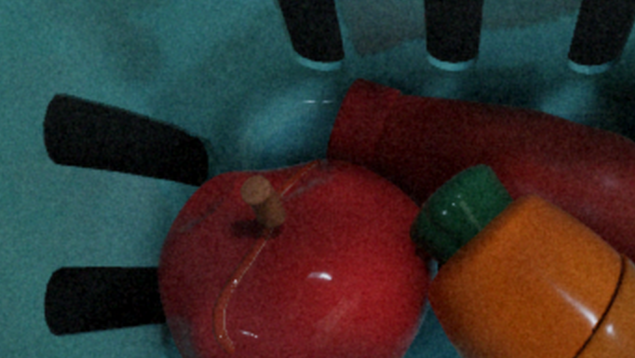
Question: Which sits in front relative to the camera, the red round toy food at (243, 299) or the spot at pixel (51, 110)?
Answer: red round toy food at (243, 299)

Question: Report the depth value at the spot at pixel (203, 94). Answer in inches.
Answer: 11.6

Question: Camera-to-spot at pixel (609, 211) range? Answer in inches.
Answer: 10.8

Question: Can you see whether the spot at pixel (326, 82) or the spot at pixel (25, 2) is farther from the camera?
Answer: spot at pixel (326, 82)

Question: What is the distance between the camera and the spot at pixel (460, 123)? Answer in inches.
Answer: 11.2

Question: what is distance of the spot at pixel (483, 276) to the camera
Answer in inches.
Answer: 9.9

